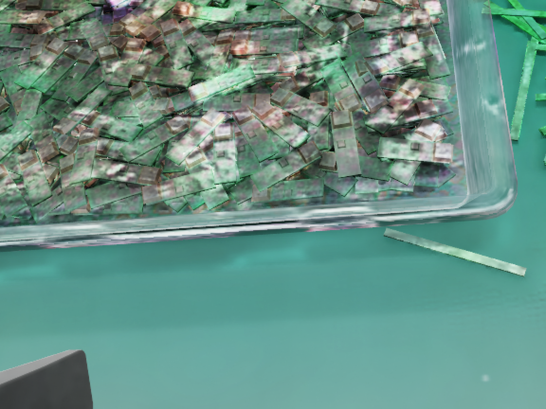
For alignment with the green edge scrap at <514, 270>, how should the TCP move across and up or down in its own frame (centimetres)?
It's 7.2 centimetres right and 4.7 centimetres down in the gripper's frame.

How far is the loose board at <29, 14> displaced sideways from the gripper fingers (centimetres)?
17.2 centimetres left, approximately.

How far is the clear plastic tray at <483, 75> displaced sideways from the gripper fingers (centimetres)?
6.3 centimetres right, approximately.

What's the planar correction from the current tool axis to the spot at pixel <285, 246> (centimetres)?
To center the spot at pixel <285, 246> on the tool axis, the gripper moves 2.4 centimetres left and 4.6 centimetres down.

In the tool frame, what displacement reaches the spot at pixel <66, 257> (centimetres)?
Using the gripper's own axes, the move from the fingertips to the spot at pixel <66, 257> is 12.6 centimetres left, 5.6 centimetres down and 17.8 centimetres forward.

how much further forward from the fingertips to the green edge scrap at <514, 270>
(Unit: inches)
Around 5.7 inches forward.

